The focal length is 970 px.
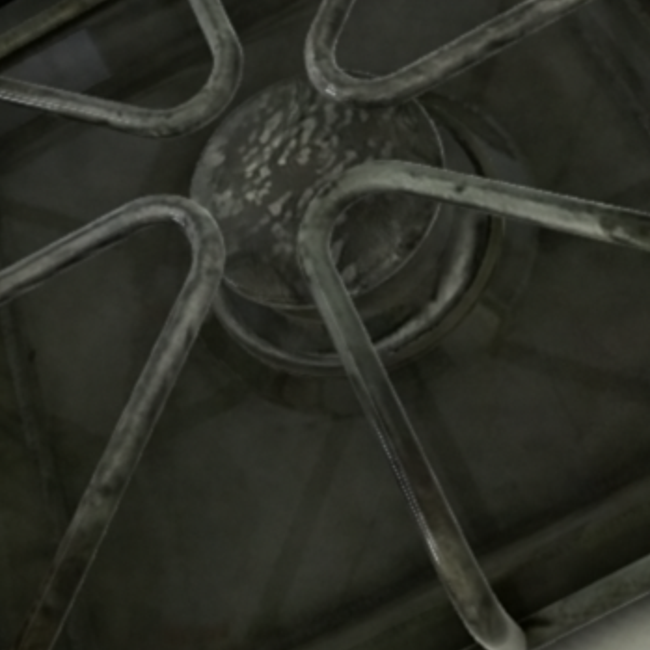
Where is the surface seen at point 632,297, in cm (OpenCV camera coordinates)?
(7.3, -0.7, 22.9)

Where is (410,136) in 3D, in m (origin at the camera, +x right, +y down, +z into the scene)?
(0.020, -0.045, 0.226)

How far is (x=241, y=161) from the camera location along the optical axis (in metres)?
0.237

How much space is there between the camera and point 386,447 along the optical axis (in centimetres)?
17.6

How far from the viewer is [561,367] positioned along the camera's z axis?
22.9 cm

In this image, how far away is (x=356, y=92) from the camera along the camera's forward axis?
0.671 ft

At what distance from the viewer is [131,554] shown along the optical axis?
9.67 inches

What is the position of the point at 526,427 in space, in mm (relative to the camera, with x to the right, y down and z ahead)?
(47, 23, 227)

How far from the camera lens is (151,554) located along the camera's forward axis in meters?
0.244

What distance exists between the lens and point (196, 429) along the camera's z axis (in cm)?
25.2

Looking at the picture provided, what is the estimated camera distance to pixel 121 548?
247 millimetres

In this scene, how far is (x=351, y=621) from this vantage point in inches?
8.71

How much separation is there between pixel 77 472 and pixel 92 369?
0.091 ft
